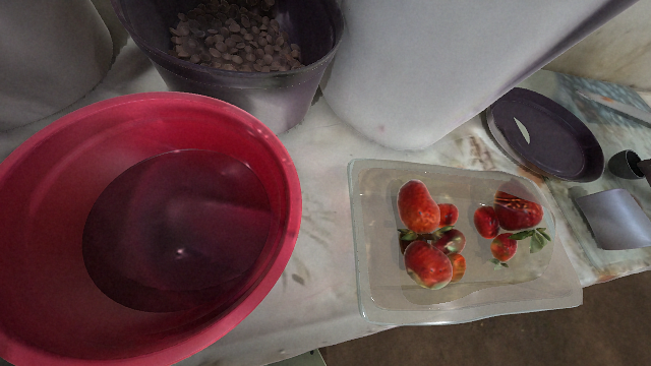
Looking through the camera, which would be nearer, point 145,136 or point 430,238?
point 145,136

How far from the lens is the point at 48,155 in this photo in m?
0.077

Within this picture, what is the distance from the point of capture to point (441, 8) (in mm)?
113

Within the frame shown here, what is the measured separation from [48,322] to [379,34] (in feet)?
0.666

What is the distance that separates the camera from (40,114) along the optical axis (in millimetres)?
145

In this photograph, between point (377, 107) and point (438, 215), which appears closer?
point (438, 215)

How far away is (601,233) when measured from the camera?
0.756 feet

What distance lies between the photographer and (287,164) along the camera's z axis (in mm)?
94

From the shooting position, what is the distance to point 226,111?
9.7 centimetres

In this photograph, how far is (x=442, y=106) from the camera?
0.530 ft

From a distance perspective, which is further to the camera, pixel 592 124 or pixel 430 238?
pixel 592 124

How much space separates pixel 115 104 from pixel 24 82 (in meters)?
0.116

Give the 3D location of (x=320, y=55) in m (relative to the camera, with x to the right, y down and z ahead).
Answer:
(-0.004, -0.111, 0.182)

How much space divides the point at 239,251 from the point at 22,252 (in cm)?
6.9

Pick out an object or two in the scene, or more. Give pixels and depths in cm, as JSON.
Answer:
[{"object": "ice cream scoop", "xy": [622, 168], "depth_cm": 28.0}, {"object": "lavender-grey utensil", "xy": [622, 227], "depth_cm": 21.7}, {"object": "dark purple disc", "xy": [556, 137], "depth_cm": 29.6}, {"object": "strawberry", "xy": [420, 211], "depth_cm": 15.2}]

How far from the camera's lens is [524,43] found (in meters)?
0.116

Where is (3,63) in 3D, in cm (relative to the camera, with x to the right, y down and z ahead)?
(-18.4, -6.8, 11.9)

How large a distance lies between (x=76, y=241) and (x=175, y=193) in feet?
0.129
